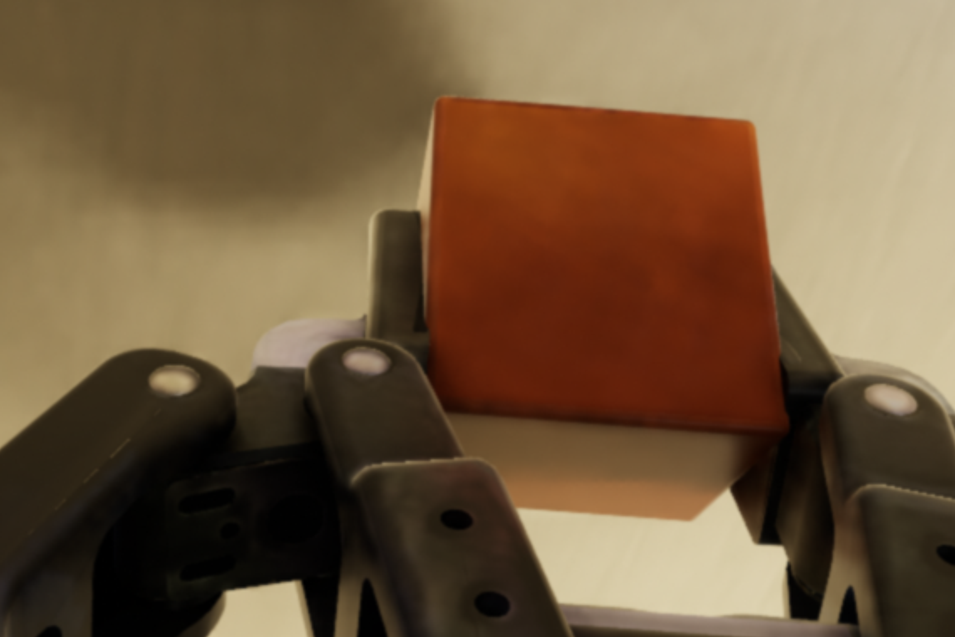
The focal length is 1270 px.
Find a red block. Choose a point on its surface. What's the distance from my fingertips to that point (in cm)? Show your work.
Where the fingertips would meet: pixel (556, 286), depth: about 17.2 cm
Red block: pixel (572, 362), depth: about 13.5 cm
Ahead = object depth - fingertip depth = 13.5 - 17.2 = -3.7 cm
Right of the fingertips: about -0.4 cm
Down from the fingertips: about 0.4 cm
Straight-line distance = sqrt(ahead^2 + right^2 + down^2) = sqrt((-3.7)^2 + (-0.4)^2 + 0.4^2) = 3.7 cm
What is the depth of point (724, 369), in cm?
13.6
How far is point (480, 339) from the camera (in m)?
0.136
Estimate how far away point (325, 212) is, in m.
0.227
